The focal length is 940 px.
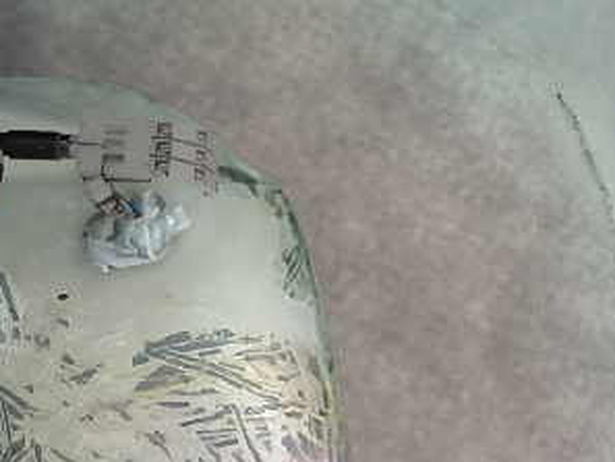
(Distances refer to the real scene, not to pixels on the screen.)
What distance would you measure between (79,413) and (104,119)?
542mm

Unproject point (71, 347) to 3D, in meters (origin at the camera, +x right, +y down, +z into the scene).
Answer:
(-0.430, 0.212, 1.747)

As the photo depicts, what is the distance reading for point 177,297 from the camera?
5.906 ft

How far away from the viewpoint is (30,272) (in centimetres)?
177.8

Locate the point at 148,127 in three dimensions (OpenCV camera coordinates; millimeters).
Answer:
(-255, -166, 1541)

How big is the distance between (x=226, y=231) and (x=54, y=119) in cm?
39.6

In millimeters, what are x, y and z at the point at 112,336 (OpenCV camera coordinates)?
(-358, 195, 1762)

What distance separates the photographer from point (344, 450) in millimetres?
1798

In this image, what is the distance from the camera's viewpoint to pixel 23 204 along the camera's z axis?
1.816m

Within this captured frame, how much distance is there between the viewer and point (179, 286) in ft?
5.928

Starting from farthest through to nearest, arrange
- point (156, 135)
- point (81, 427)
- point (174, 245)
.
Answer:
point (174, 245) → point (81, 427) → point (156, 135)

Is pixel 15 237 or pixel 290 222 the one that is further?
pixel 290 222

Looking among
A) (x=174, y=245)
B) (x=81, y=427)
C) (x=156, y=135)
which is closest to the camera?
(x=156, y=135)

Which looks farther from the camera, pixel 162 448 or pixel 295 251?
pixel 295 251

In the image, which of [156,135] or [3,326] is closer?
[156,135]

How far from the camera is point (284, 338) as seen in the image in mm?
1822

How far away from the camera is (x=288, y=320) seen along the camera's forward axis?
1836mm

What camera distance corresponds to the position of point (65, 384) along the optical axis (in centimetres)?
172.8

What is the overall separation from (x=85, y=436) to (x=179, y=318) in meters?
0.269

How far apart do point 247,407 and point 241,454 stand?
8.8cm

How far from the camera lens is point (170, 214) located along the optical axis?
1828mm

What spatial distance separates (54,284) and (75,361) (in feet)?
0.489

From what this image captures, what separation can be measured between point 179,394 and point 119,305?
0.201 m
